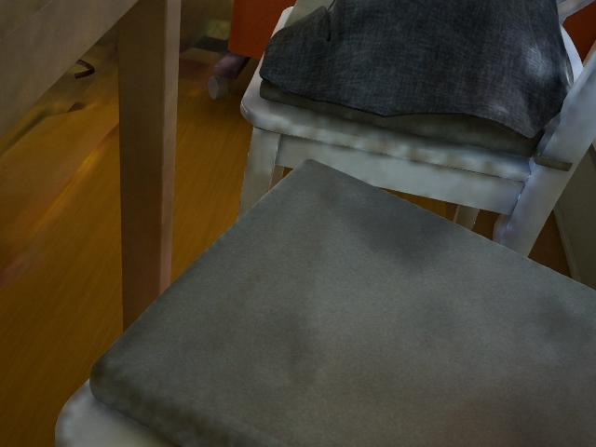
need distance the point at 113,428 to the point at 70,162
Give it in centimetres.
118 cm
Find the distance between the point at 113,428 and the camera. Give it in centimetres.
50 cm
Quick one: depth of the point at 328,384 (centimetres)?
51 cm
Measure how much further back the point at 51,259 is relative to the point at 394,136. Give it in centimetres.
40 cm
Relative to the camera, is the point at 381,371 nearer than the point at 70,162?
yes
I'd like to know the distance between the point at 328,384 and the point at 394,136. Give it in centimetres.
48 cm
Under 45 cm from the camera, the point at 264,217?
no
